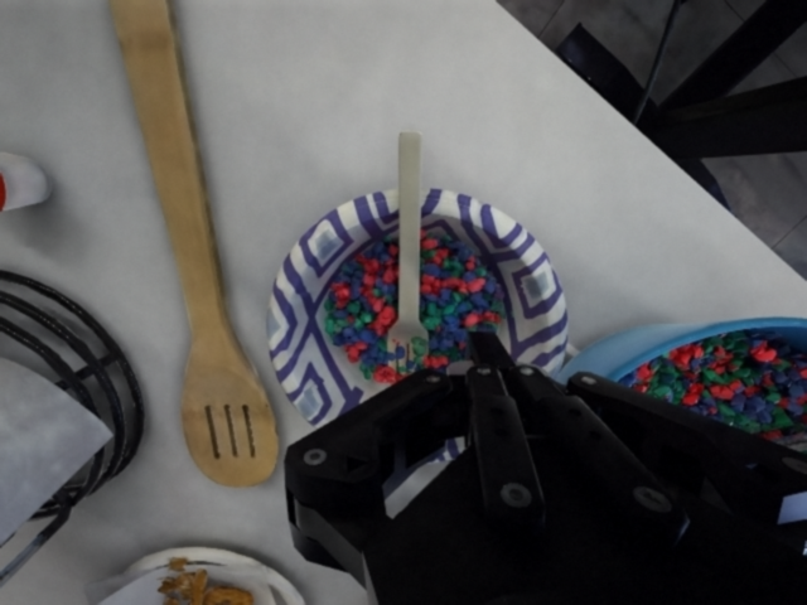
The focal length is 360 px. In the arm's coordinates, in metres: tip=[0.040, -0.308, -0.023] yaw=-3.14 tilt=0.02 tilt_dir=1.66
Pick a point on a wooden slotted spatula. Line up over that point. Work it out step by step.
Wooden slotted spatula: pixel (213, 369)
Spot straight below the gripper: (467, 324)
Error right in the image ≈ -0.152 m
Error up in the image ≈ -0.034 m
Image right, in the arm's axes = (cos(yaw), sin(yaw)) = (cos(-3.14), sin(-3.14)) = (-1.000, -0.002)
Image up, in the arm's axes = (-sin(yaw), cos(yaw)) = (0.002, -1.000)
Move = error right · image right + error up · image up = -0.152 · (-1.000, -0.002) + (-0.034) · (0.002, -1.000) = (0.152, 0.034) m
New position = tip + move = (0.040, -0.308) + (0.152, 0.034) = (0.192, -0.274) m
Distance to move = √(0.152² + 0.034²) = 0.156 m
Lined up before the move (within 0.02 m)? 0.156 ≥ 0.02, so no
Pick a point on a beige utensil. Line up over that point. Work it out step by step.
Beige utensil: pixel (409, 237)
Spot straight below the gripper: (467, 324)
Error right in the image ≈ -0.034 m
Error up in the image ≈ 0.052 m
Image right, in the arm's axes = (cos(yaw), sin(yaw)) = (cos(-3.14), sin(-3.14)) = (-1.000, -0.002)
Image up, in the arm's axes = (-sin(yaw), cos(yaw)) = (0.002, -1.000)
Move = error right · image right + error up · image up = -0.034 · (-1.000, -0.002) + 0.052 · (0.002, -1.000) = (0.034, -0.052) m
New position = tip + move = (0.040, -0.308) + (0.034, -0.052) = (0.074, -0.360) m
Distance to move = √(0.034² + (-0.052)²) = 0.062 m
Lined up before the move (within 0.02 m)? 0.062 ≥ 0.02, so no
